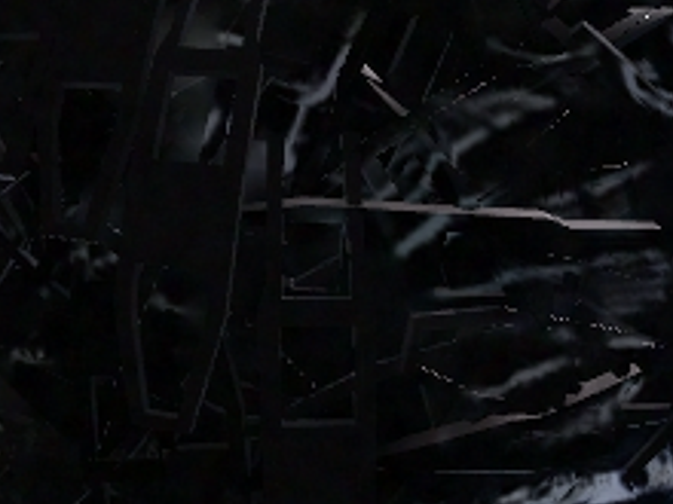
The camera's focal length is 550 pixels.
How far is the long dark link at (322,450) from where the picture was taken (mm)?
99 mm.
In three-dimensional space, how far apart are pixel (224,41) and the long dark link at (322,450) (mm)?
89 mm.
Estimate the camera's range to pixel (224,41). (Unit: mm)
115 mm.
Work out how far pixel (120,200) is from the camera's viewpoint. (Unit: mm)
113 mm.
